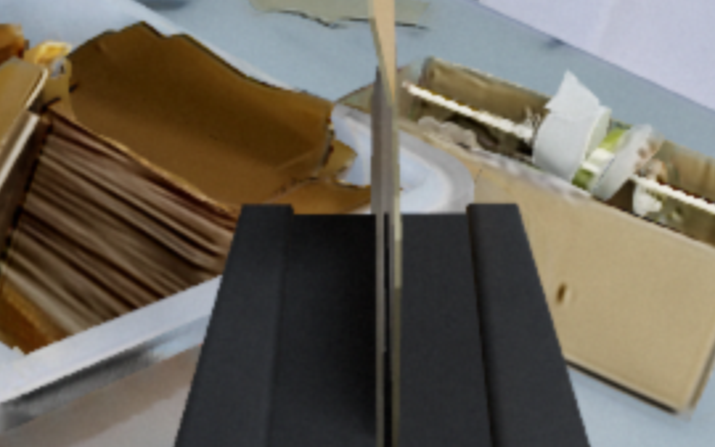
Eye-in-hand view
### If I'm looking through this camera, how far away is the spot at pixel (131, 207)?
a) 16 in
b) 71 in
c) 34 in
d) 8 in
a) 16 in

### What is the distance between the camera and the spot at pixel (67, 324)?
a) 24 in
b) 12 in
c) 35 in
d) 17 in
d) 17 in

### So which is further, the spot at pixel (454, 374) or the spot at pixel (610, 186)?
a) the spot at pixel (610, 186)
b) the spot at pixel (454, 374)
a) the spot at pixel (610, 186)

